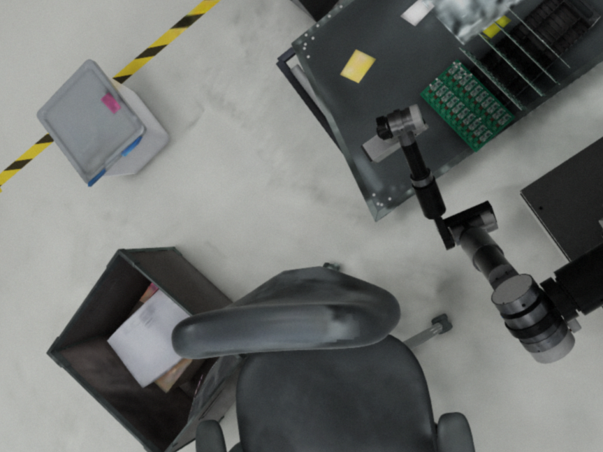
Query: Less than 230 centimeters between the lens and the green circuit board panel at (x=464, y=111)?
A. No B. Yes
Result: B
Query: what is distance of point (x=476, y=335) to the camera
A. 192 centimeters B. 119 centimeters C. 310 centimeters
Result: A
Query: What's the depth of point (x=369, y=214) in this frame?
A. 99 centimeters B. 200 centimeters
Result: B
Query: I'm trying to figure out if the black office chair at (x=303, y=324) or the black slotted rack at (x=570, y=10) is closer to the camera. Which?
A. the black slotted rack B. the black office chair
Result: B
Query: If you measured from the camera, how much farther would point (x=439, y=117) be than point (x=594, y=212)?
A. 30 centimeters B. 50 centimeters
Result: A
